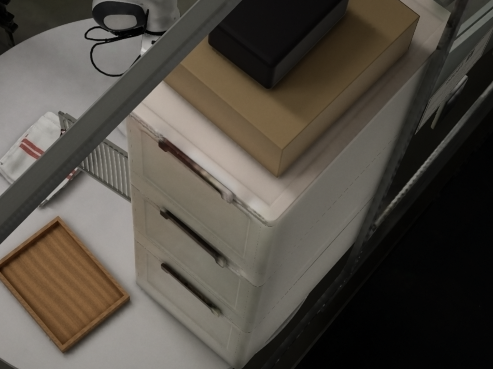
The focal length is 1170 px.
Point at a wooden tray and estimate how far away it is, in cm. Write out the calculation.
Location: (101, 318)
Endpoints: (61, 349), (126, 297)
Size in the image = √((126 - 61)² + (349 - 297)²) = 83 px
Real size ≈ 17.1 cm
Distance = focal length · real size / size in the image = 1170 · 17.1 / 83 = 241.0 cm
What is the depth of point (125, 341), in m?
2.442
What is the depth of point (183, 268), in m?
2.162
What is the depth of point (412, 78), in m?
1.827
